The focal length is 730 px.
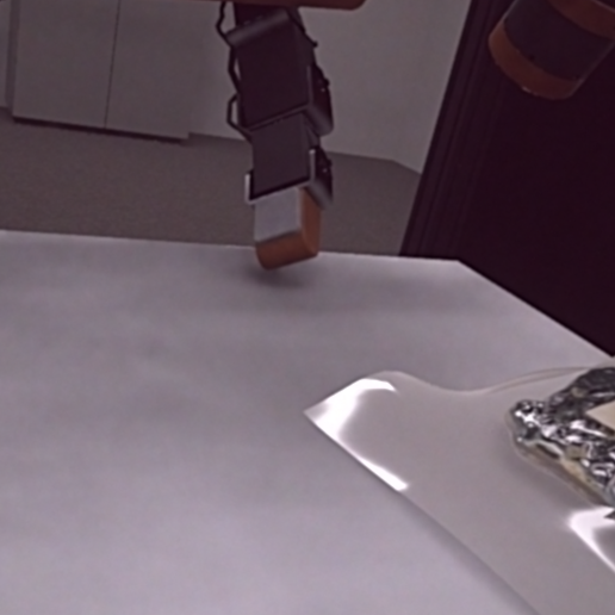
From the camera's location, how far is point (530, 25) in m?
0.442

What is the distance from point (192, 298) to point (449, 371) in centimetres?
10.7

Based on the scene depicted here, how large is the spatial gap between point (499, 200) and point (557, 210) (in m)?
0.181

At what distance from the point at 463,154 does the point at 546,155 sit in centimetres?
44.7

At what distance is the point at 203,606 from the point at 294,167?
0.225 m

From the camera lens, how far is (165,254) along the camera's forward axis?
0.339m

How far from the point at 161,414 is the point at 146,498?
4.0 cm

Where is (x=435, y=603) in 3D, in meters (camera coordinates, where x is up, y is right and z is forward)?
(-0.067, 0.029, 0.165)

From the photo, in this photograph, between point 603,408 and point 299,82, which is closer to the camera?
point 603,408

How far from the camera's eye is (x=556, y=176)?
1.739 m

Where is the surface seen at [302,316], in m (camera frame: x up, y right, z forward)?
(-0.004, -0.002, 0.306)

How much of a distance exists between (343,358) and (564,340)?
132 mm

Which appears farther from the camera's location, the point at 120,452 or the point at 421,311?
the point at 421,311

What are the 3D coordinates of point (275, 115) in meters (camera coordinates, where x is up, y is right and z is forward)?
(0.093, -0.015, 0.353)

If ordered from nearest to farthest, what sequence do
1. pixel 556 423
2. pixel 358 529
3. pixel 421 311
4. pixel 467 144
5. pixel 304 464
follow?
pixel 358 529, pixel 304 464, pixel 556 423, pixel 421 311, pixel 467 144

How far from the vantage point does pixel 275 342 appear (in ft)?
0.905

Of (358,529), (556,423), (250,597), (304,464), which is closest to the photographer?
(250,597)

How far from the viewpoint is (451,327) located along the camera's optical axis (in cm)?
33.4

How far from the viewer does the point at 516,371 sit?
0.303 m

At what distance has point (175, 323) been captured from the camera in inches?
10.68

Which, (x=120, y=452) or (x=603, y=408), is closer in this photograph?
(x=120, y=452)

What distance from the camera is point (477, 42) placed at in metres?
1.355

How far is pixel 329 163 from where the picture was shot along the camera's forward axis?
344 mm
